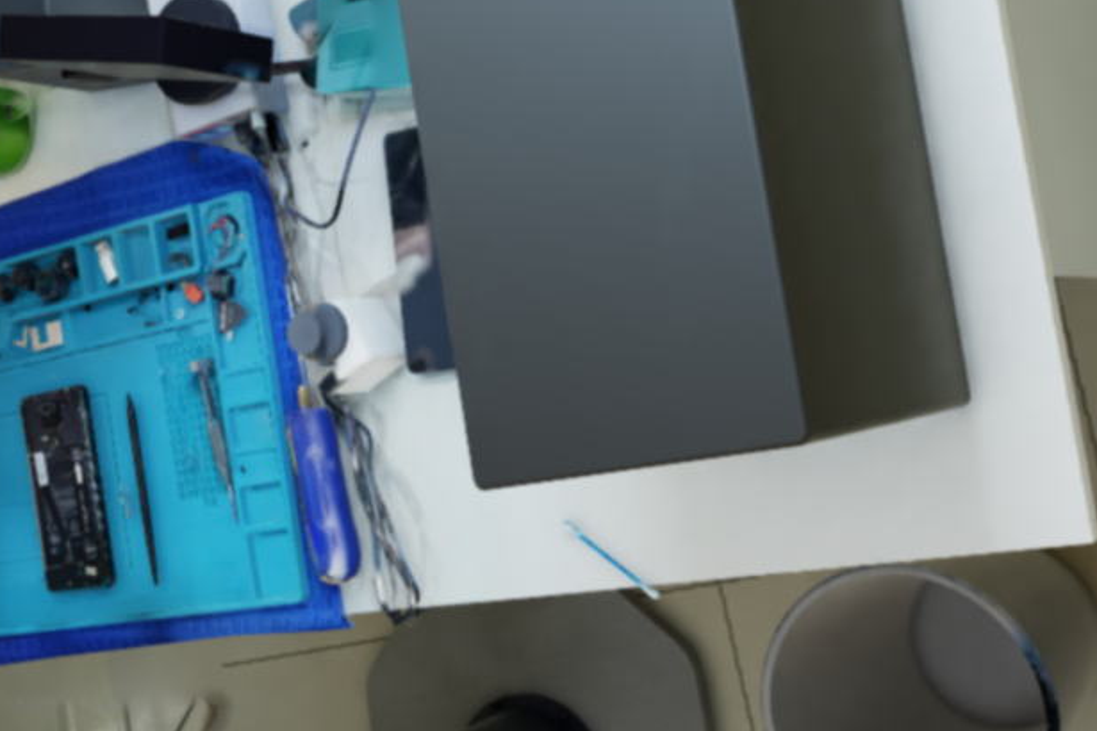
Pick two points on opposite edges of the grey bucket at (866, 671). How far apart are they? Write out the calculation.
Real span ≈ 30.0 cm
Edges: (763, 729), (1085, 698)
Span in the image = √((1085 − 763)² + (729 − 698)²) = 323 px
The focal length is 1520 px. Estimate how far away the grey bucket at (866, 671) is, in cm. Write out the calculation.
Distance = focal length × real span / span in the image = 1520 × 30.0 / 323 = 141.2 cm
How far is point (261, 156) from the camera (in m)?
1.097
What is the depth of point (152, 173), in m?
1.152
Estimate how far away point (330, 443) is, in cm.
105.2
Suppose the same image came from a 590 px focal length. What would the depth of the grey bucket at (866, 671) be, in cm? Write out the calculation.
Distance = focal length × real span / span in the image = 590 × 30.0 / 323 = 54.8 cm
